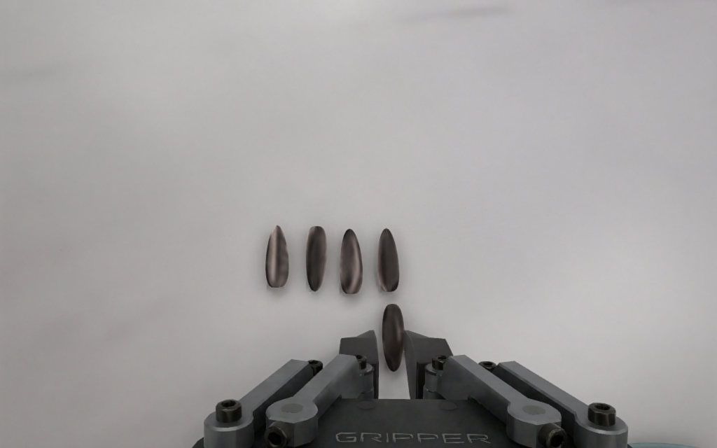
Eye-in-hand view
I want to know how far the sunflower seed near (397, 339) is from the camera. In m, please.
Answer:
0.228
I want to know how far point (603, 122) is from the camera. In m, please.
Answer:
0.266
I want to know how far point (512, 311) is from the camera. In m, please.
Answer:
0.237
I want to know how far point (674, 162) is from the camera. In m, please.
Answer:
0.259
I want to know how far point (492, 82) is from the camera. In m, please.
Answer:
0.273
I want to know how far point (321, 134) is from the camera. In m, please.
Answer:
0.265
